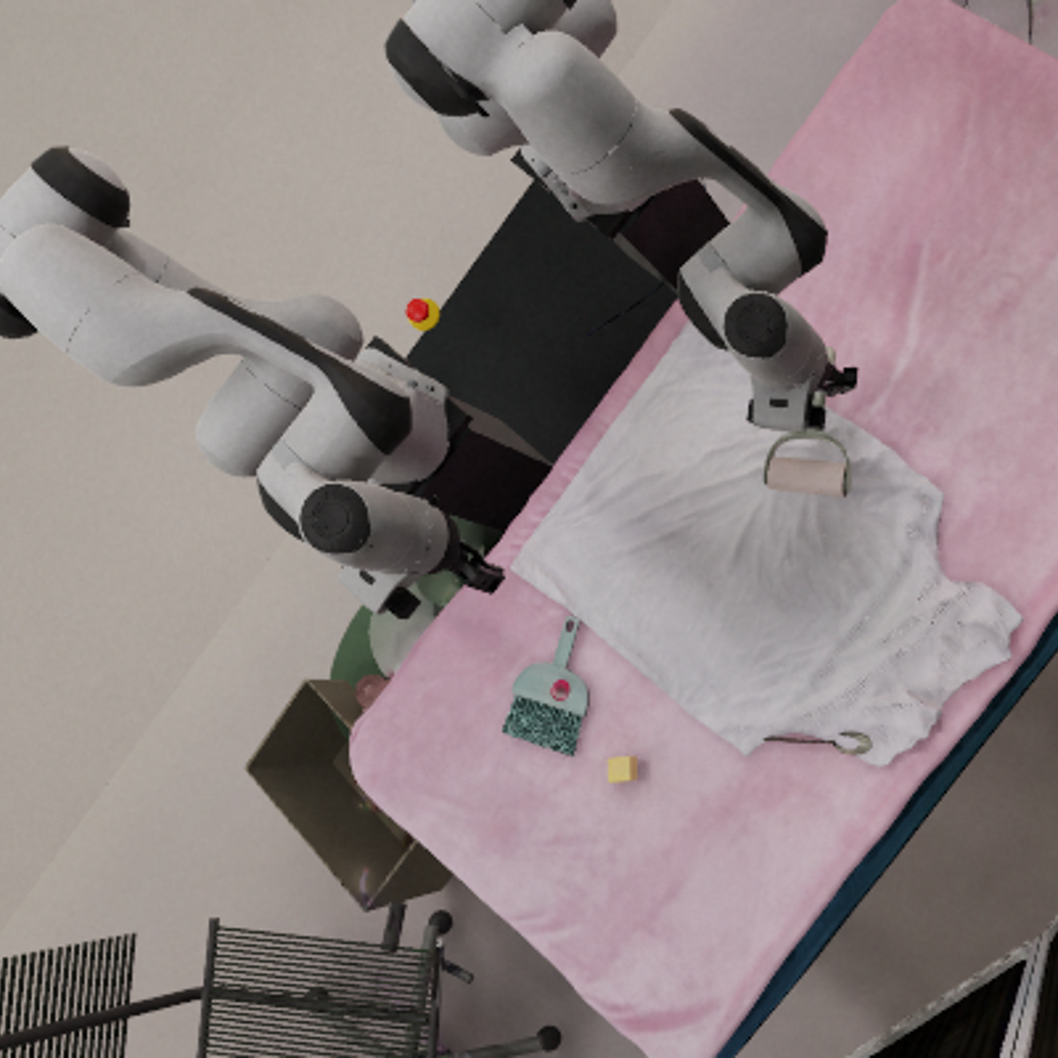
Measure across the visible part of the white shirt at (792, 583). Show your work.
True size: about 60.1 cm
Endpoints: (600, 439), (946, 698)
Apparent size = sqrt((946 - 600)^2 + (698 - 439)^2) = 432 px
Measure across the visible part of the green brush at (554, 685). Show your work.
True size: about 18.8 cm
Endpoints: (536, 745), (575, 616)
Apparent size = sqrt((575 - 536)^2 + (745 - 616)^2) = 135 px
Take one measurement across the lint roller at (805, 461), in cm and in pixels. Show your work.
True size: about 11.2 cm
Endpoints: (767, 457), (851, 466)
Apparent size = sqrt((851 - 767)^2 + (466 - 457)^2) = 84 px
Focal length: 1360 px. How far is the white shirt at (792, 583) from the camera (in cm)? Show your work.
Distance from the camera = focal length * true size / apparent size = 1360 * 60.1 / 432 = 189.2 cm
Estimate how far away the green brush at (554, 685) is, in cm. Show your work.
Distance from the camera = focal length * true size / apparent size = 1360 * 18.8 / 135 = 189.4 cm
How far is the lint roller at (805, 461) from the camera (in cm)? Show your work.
Distance from the camera = focal length * true size / apparent size = 1360 * 11.2 / 84 = 181.3 cm
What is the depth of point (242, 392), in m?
1.643
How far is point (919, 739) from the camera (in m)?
1.752
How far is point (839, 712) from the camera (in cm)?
180.0
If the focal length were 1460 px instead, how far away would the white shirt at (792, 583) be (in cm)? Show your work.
Distance from the camera = focal length * true size / apparent size = 1460 * 60.1 / 432 = 203.1 cm
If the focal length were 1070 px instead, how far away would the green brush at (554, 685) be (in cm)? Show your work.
Distance from the camera = focal length * true size / apparent size = 1070 * 18.8 / 135 = 149.0 cm
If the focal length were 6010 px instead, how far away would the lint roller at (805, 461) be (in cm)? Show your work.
Distance from the camera = focal length * true size / apparent size = 6010 * 11.2 / 84 = 801.3 cm
